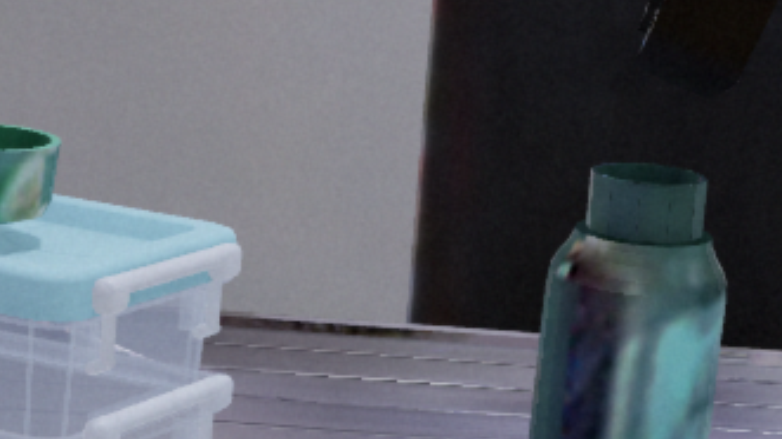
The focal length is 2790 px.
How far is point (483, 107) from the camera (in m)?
1.146
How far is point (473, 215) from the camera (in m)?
1.154
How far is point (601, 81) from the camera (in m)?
1.148
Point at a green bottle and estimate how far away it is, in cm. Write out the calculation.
Location: (655, 249)
Opposite edges: (538, 339), (718, 360)
Size in the image = sqrt((718 - 538)^2 + (360 - 339)^2) = 181 px
Actual size ≈ 5.3 cm
Depth = focal length * actual size / size in the image = 2790 * 5.3 / 181 = 81.7 cm
